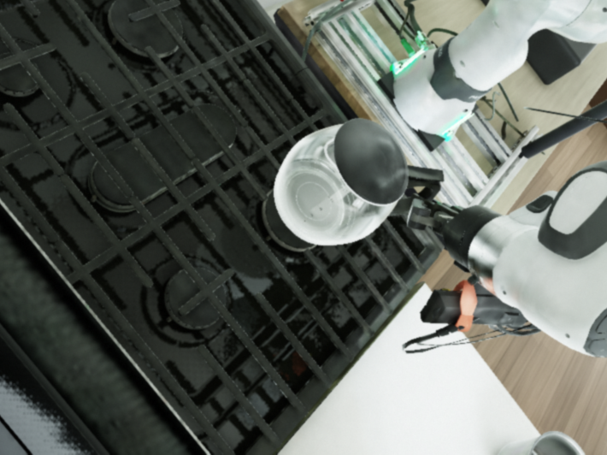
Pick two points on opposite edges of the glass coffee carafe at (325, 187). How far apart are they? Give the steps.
Actual size ≈ 14.4 cm
Edge pixels: (290, 149), (369, 233)
Size in pixels = √((369 − 290)² + (233 − 149)²) = 115 px
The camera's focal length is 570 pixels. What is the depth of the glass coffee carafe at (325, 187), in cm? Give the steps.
Distance = focal length × actual size / size in pixels = 570 × 14.4 / 115 = 71.4 cm
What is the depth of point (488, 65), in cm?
94.0
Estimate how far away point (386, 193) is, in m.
0.675
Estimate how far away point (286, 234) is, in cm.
82.4
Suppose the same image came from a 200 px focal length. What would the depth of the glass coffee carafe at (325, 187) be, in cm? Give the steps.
Distance = focal length × actual size / size in pixels = 200 × 14.4 / 115 = 25.0 cm
